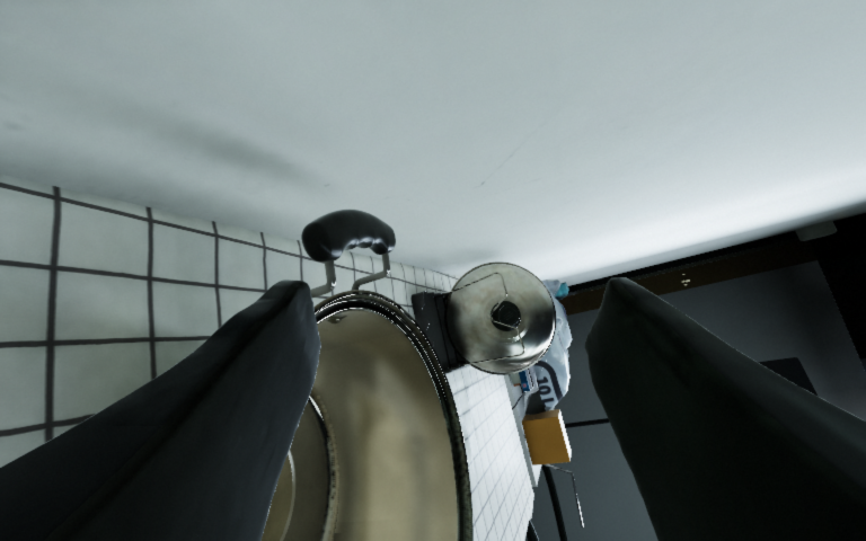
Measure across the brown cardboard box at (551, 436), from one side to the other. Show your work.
Real size ≈ 11.6 cm
Opposite edges: (526, 443), (566, 433)
Apparent size = sqrt((566 - 526)^2 + (443 - 433)^2) = 41 px
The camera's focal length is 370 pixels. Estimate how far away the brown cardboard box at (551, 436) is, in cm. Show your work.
Distance from the camera = focal length * real size / apparent size = 370 * 11.6 / 41 = 104.7 cm
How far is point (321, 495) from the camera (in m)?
0.318
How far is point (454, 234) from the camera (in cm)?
50.3
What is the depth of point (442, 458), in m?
0.302
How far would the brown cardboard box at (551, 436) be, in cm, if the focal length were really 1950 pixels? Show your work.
Distance from the camera = focal length * real size / apparent size = 1950 * 11.6 / 41 = 551.7 cm
